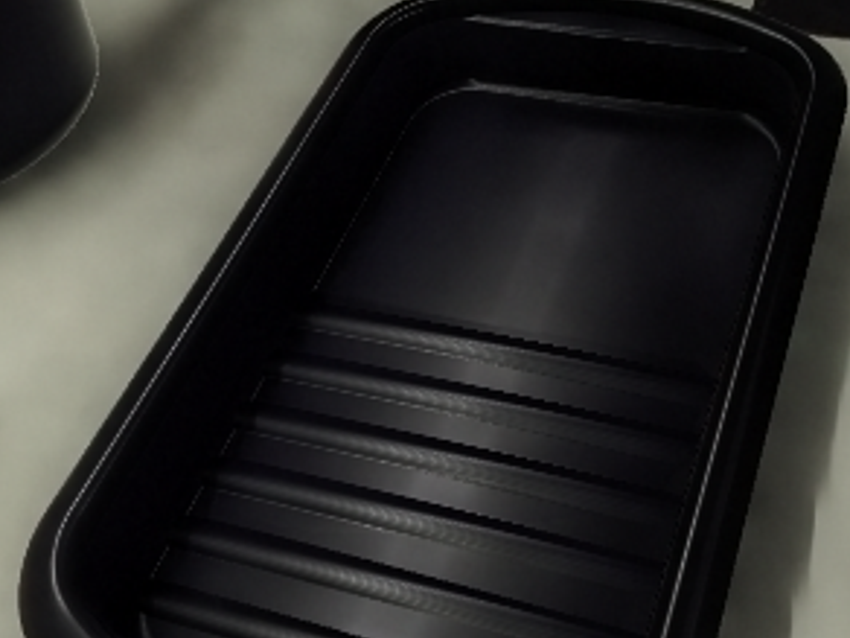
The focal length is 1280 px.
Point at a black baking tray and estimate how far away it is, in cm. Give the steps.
Location: (481, 423)
Opposite edges: (166, 327), (756, 471)
Size in the image = √((756 - 166)² + (471 - 327)²) = 607 px
Physical size ≈ 15.0 cm
Depth = focal length · physical size / size in the image = 1280 · 15.0 / 607 = 31.6 cm
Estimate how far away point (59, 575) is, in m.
0.28
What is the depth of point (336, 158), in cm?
37.8
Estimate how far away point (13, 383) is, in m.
0.36
